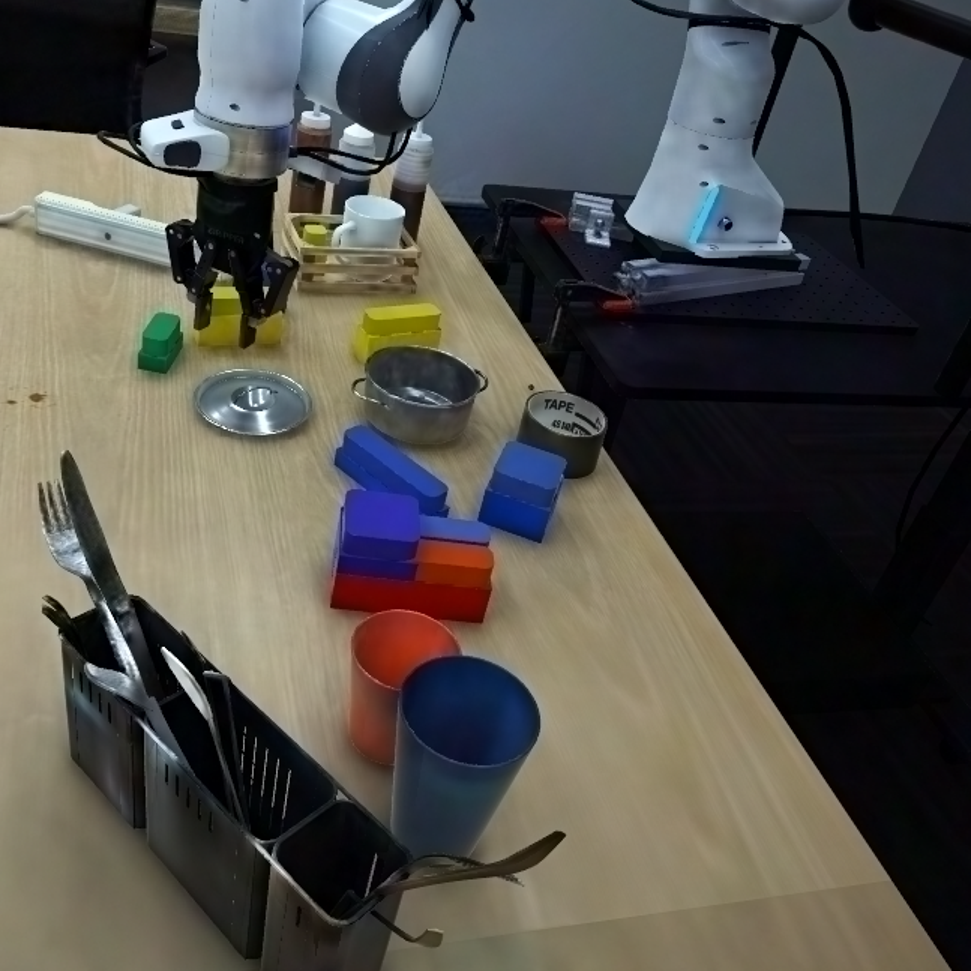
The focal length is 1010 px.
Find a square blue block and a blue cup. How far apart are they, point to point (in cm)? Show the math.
Square blue block: at (511, 483), depth: about 91.0 cm
Blue cup: at (443, 796), depth: about 58.0 cm
Difference in the image plane: about 18.7 cm
Depth difference = 91.0 - 58.0 = 33.0 cm
Distance = sqrt(difference in the image plane^2 + depth difference^2) = sqrt(18.7^2 + 33.0^2) = 37.9 cm
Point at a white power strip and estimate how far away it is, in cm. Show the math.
Position in the image: (69, 210)
Edges: (97, 250), (107, 208)
Size in the image = sqrt((107 - 97)^2 + (250 - 208)^2) = 43 px
Real size: about 5.4 cm
Depth = focal length * real size / size in the image = 1010 * 5.4 / 43 = 126.8 cm
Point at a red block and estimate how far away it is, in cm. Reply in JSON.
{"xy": [453, 593], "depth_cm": 80.8}
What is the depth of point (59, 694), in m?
0.702
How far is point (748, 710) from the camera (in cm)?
79.6
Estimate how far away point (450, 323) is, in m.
1.269
